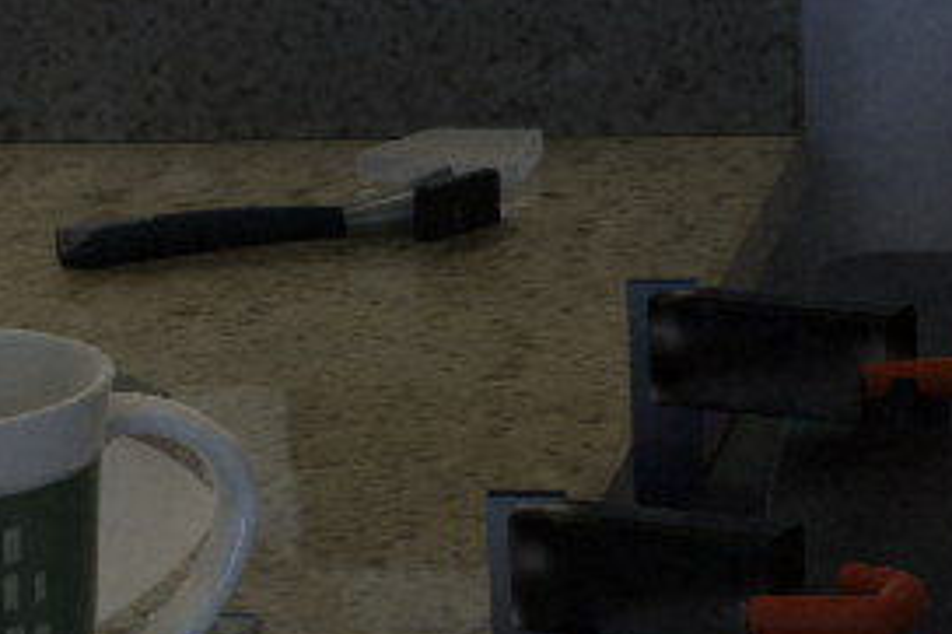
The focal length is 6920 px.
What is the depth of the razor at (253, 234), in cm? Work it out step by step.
Physical size: about 13.5 cm
Edge pixels: (59, 265), (499, 195)
Size in the image = sqrt((499 - 59)^2 + (265 - 195)^2) = 446 px
Depth = focal length * physical size / size in the image = 6920 * 13.5 / 446 = 209.5 cm
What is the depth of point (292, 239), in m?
2.066
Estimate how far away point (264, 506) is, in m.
1.810
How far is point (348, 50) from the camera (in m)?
2.194
